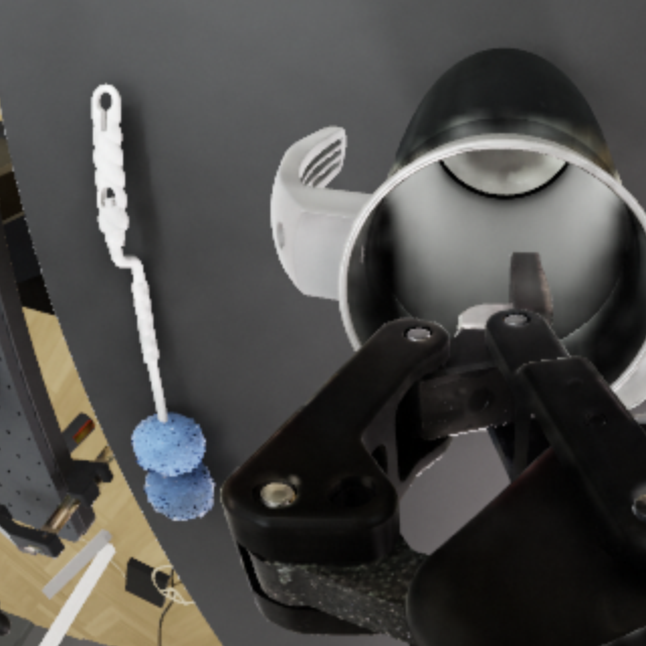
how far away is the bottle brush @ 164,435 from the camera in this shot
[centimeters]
Around 48.3 cm

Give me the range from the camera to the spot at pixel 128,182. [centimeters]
Around 43.4 cm

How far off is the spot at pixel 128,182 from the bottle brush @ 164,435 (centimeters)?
Around 18.9 cm

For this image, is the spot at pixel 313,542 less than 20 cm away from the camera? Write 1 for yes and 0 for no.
1

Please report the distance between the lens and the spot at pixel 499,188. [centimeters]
Around 36.0 cm

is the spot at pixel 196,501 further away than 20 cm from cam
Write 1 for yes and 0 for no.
1

